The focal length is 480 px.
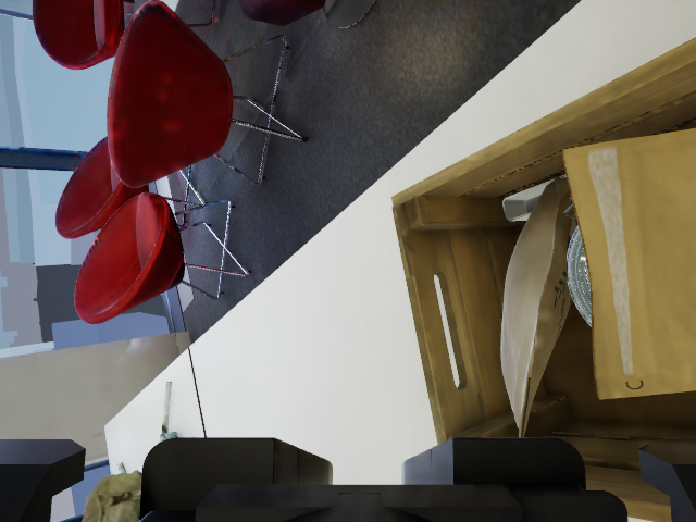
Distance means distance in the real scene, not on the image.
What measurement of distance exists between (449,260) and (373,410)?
0.328m

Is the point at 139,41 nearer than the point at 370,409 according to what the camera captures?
No

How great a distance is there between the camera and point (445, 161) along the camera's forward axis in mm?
509

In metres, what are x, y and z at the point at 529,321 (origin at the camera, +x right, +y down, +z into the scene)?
(0.105, 0.035, 0.274)

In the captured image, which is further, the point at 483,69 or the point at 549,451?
the point at 483,69

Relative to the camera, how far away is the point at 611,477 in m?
0.275

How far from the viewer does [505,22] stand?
126.4cm

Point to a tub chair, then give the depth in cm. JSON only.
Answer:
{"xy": [189, 107], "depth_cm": 184.1}

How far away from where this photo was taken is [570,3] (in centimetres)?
111.6

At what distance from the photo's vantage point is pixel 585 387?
38.9 cm

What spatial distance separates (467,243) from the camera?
0.402 m

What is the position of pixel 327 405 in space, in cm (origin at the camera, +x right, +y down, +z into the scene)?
(-3.0, 22.0, 73.5)

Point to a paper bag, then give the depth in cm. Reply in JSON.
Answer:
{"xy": [543, 319], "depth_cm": 27.8}

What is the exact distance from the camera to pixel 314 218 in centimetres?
210.4

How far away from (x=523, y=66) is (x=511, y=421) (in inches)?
12.05

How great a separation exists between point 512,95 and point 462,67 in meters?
1.055

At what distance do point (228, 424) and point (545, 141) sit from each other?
0.981 meters

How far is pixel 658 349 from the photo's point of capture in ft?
0.734

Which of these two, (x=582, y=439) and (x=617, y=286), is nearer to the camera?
(x=617, y=286)
